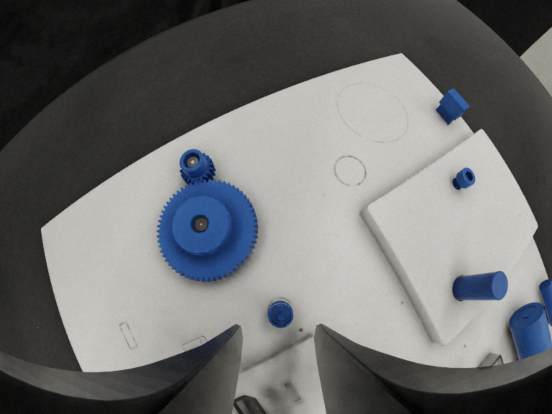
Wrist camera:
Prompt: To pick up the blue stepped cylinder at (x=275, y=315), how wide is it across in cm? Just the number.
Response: 1.3

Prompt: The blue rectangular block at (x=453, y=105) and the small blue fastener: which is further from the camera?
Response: blue rectangular block

